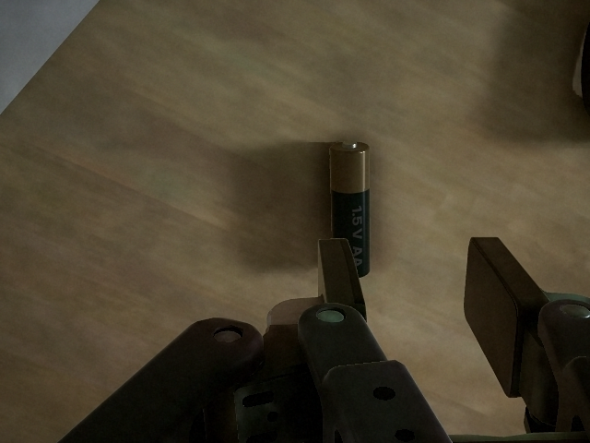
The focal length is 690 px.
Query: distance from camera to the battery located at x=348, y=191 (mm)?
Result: 239 millimetres
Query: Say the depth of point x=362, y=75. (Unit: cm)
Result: 23.9 centimetres
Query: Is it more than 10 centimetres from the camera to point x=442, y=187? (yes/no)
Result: yes
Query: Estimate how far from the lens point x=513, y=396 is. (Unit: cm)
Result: 13.6 centimetres
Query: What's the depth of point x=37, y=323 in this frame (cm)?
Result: 27.3 centimetres
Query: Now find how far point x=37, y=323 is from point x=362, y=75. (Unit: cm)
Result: 15.9 centimetres
